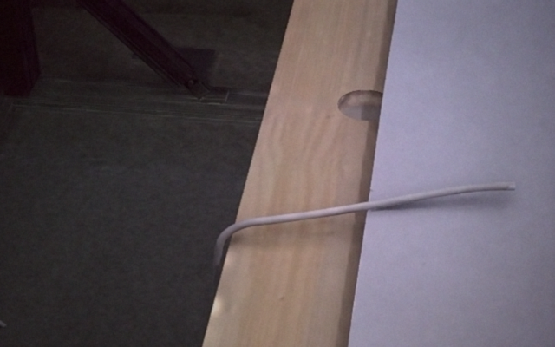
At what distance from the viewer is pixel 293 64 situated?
3.962 feet

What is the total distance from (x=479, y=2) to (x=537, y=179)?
27.3cm

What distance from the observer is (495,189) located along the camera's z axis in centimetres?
99.9

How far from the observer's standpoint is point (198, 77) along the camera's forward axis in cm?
225.3

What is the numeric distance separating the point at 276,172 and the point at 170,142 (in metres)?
1.146

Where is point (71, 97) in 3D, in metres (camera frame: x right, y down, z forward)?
(-0.341, -0.126, 2.288)

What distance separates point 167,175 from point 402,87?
1038 millimetres

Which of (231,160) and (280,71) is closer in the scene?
(280,71)

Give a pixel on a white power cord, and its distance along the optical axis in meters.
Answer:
(453, 191), 0.999 meters

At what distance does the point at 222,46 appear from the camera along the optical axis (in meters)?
2.453

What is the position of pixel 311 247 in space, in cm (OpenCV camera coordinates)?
(2.5, 5.4, 100.1)

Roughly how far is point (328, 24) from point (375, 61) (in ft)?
0.251

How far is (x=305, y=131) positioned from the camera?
1.123m

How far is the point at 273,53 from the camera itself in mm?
2430

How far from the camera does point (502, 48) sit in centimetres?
118.7

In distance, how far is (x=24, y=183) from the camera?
6.975 ft

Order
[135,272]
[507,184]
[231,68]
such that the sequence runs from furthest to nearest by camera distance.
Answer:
[231,68], [135,272], [507,184]

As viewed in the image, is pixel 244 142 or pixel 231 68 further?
pixel 231 68
